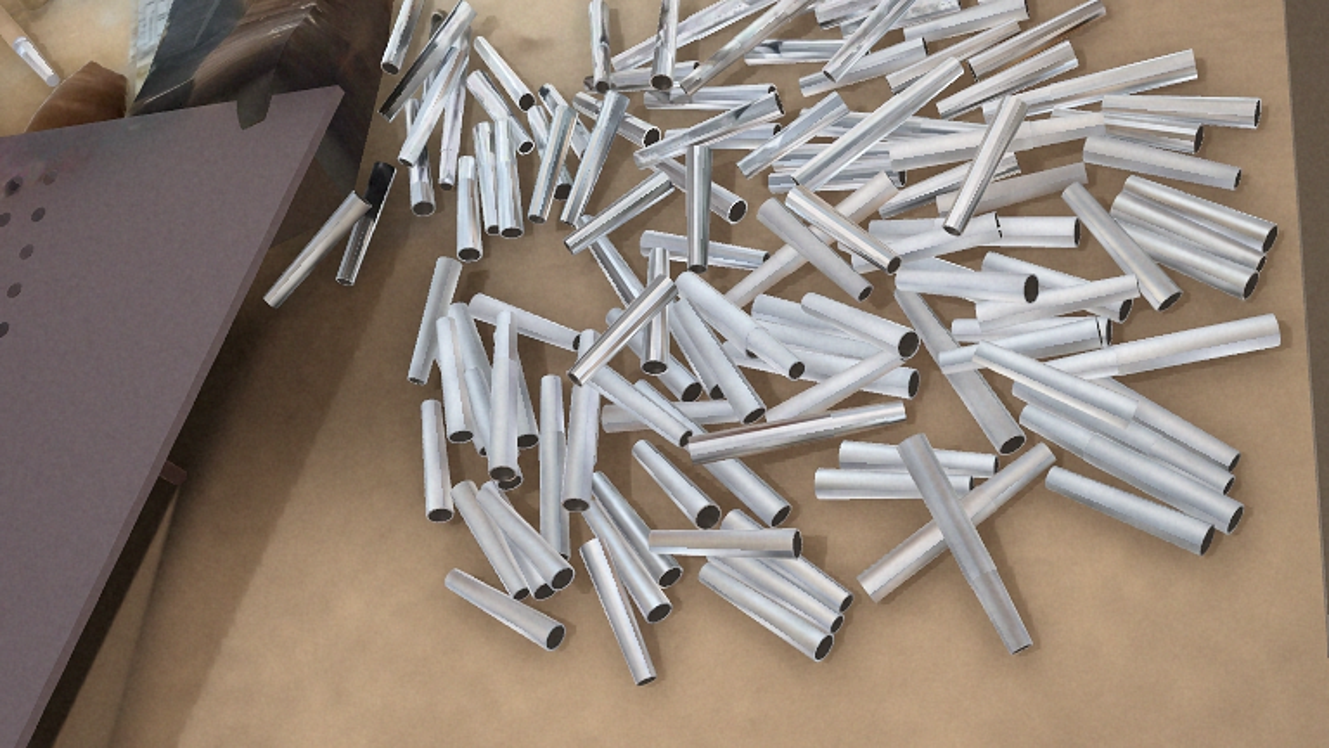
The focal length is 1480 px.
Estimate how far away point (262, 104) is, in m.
0.493
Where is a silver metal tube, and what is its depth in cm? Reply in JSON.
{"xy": [739, 565], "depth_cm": 40.2}
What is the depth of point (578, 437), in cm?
42.9
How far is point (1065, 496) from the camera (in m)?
0.381
